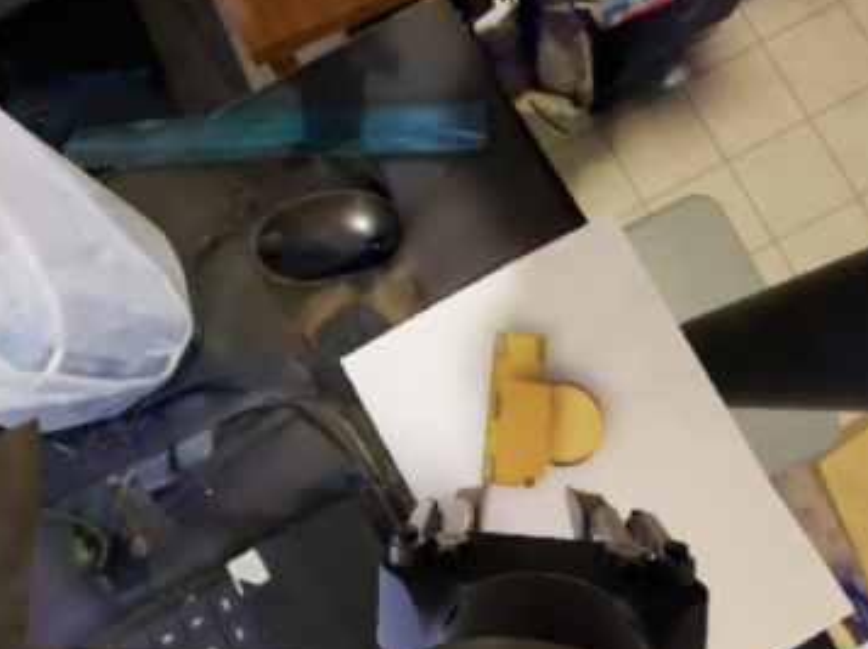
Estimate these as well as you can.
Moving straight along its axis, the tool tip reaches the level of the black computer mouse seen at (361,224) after 2.2cm.
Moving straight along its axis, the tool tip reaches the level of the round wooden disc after 3.8cm.
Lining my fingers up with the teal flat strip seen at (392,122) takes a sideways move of 9.5cm left.
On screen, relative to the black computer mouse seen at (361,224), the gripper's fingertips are lower.
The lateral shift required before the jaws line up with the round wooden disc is 3.2cm right.
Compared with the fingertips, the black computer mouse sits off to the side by 10.6cm left.
